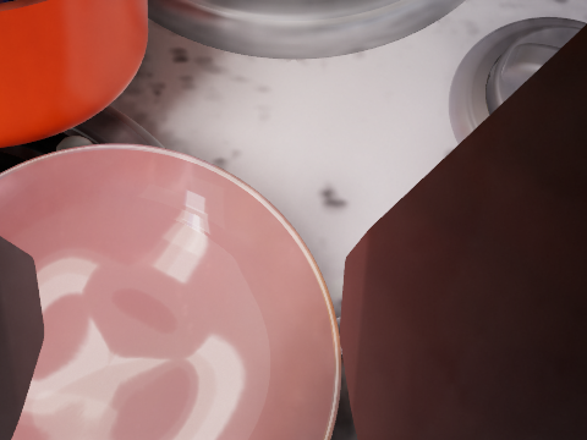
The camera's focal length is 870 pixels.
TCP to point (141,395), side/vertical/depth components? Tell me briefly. 15 mm to the left, 66 mm down and 54 mm forward.
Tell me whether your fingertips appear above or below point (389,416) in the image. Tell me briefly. In the image, the fingertips are above point (389,416).
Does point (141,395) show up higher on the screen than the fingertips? No.
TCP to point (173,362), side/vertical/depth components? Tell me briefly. 8 mm to the left, 61 mm down and 60 mm forward.
